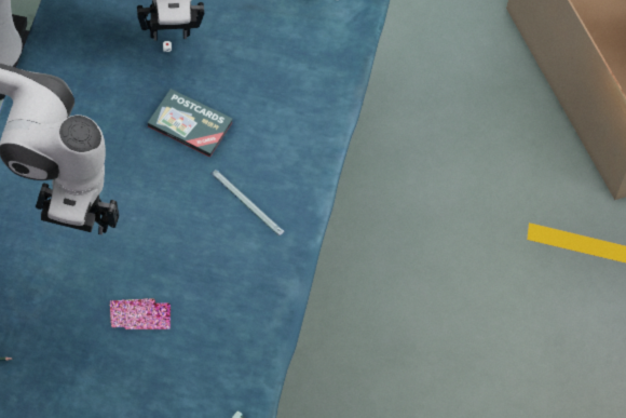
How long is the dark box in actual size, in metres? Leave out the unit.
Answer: 0.15
